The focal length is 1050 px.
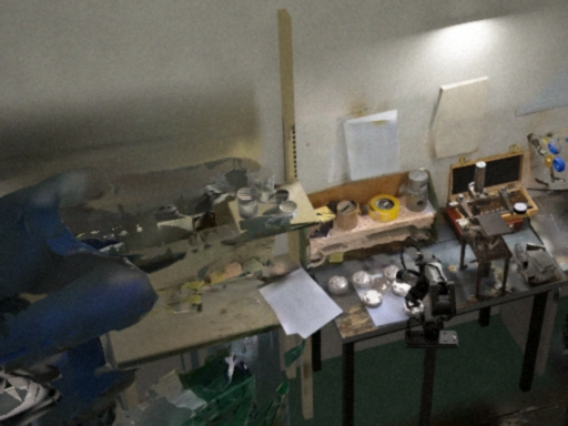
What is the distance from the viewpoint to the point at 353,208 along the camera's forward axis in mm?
4513

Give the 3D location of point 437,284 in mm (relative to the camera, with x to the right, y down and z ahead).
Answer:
(565, 263, 3874)

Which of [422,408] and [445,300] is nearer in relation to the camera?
[445,300]

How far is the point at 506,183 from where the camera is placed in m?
4.791

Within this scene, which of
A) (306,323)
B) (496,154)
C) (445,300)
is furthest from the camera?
(496,154)

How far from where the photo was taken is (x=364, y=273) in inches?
175.51

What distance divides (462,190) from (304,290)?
34.67 inches

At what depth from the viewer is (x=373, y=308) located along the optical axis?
14.310 ft

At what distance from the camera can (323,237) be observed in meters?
4.464

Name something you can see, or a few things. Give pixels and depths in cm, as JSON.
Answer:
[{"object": "dark brown metal stand", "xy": [488, 255], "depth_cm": 426.2}, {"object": "white paper", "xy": [305, 301], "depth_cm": 441.6}, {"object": "tan brown cylinder", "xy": [348, 216], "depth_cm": 444.3}, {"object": "dark grey metal plate", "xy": [499, 225], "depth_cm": 423.3}, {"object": "stacked grey pistons", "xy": [419, 203], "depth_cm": 453.0}]

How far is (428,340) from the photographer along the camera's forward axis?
417.8 cm

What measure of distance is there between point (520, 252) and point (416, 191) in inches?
20.25

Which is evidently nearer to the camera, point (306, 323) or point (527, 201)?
point (306, 323)

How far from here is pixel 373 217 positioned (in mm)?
4530

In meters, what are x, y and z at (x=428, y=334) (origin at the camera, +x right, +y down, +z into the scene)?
(0.572, 0.480, 4.158)

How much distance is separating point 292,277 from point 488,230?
0.869 metres

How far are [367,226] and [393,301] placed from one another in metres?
0.344

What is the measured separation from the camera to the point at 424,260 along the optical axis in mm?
4088
